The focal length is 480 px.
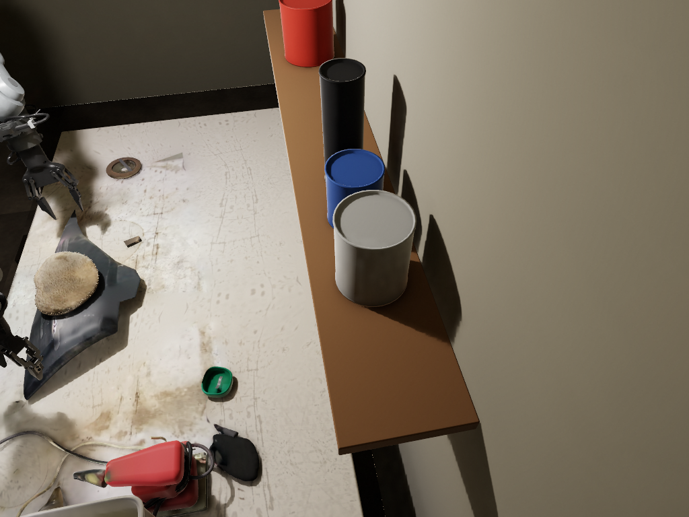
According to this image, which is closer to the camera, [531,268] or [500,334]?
[531,268]

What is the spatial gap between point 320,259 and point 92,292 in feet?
2.119

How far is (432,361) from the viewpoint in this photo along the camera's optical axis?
574 mm

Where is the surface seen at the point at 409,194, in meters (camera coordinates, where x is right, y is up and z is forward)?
(0.093, 0.091, 0.683)

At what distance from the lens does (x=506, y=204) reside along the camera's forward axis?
15.34 inches

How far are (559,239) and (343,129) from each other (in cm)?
42.4

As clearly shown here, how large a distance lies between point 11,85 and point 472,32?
1021 mm

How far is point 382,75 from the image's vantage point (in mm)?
737

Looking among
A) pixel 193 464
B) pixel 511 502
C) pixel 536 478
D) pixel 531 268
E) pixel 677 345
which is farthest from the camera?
pixel 193 464

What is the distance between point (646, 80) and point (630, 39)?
0.078 ft

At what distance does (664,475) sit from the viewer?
0.254 meters

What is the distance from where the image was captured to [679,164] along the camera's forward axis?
0.216m

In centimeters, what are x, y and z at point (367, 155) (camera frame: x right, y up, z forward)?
(3.2, 14.7, 68.0)

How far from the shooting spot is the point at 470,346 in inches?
20.58

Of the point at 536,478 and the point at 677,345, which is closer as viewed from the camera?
the point at 677,345

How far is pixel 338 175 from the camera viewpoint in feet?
2.144

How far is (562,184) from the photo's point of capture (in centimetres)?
30.7
